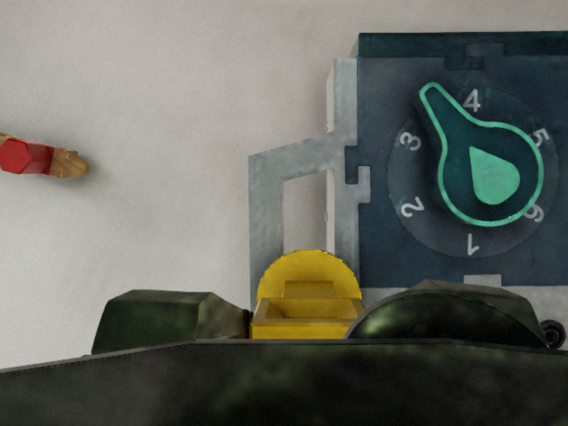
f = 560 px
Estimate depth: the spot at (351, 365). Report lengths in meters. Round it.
about 0.07 meters
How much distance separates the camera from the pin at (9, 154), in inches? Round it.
about 11 inches
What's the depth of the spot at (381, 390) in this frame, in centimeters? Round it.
about 7 centimeters
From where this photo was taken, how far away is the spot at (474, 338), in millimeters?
about 87 millimeters
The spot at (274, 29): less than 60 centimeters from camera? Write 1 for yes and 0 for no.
1
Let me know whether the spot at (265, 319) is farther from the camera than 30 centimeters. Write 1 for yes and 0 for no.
0
